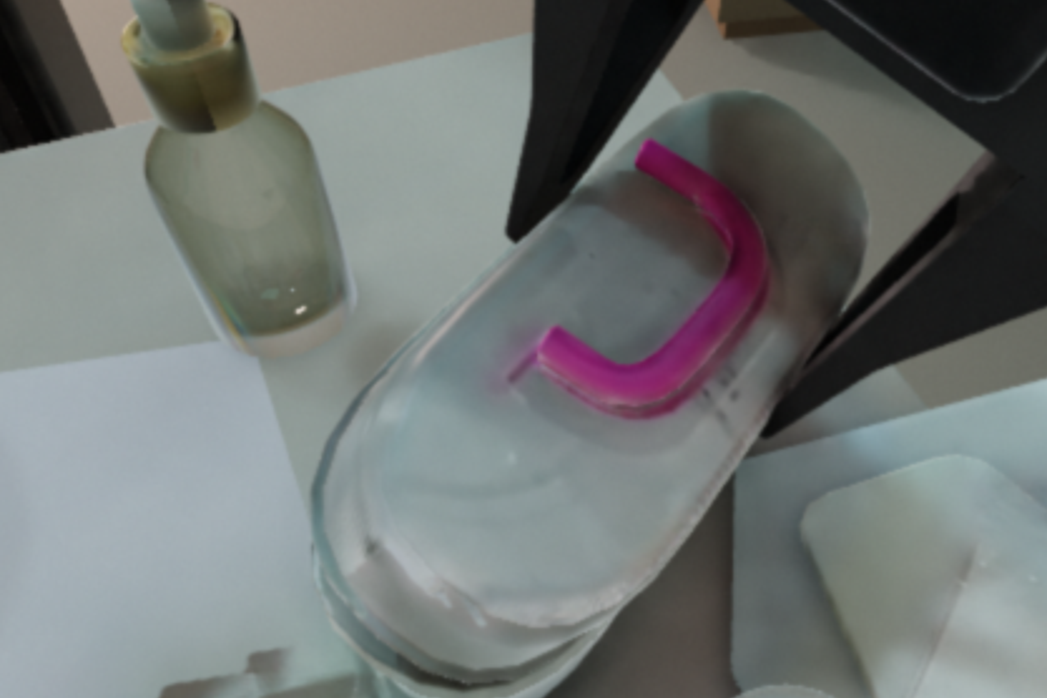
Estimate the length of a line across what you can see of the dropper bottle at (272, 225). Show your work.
Physical span ≈ 4.0 cm
Opposite edges: (178, 254), (333, 207)
Apparent span = √((333 - 178)² + (254 - 207)²) = 162 px
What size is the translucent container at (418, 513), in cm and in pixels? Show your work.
Physical span ≈ 14.6 cm
Opposite edges: (358, 652), (820, 130)
Apparent span = √((820 - 358)² + (652 - 130)²) = 697 px
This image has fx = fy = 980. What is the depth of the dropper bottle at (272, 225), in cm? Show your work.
Depth = focal length × physical span / apparent span = 980 × 4.0 / 162 = 24.2 cm
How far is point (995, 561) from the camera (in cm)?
24.6
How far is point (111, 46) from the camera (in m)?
1.570
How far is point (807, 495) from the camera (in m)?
0.259
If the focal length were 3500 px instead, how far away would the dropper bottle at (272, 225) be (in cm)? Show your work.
Depth = focal length × physical span / apparent span = 3500 × 4.0 / 162 = 86.4 cm
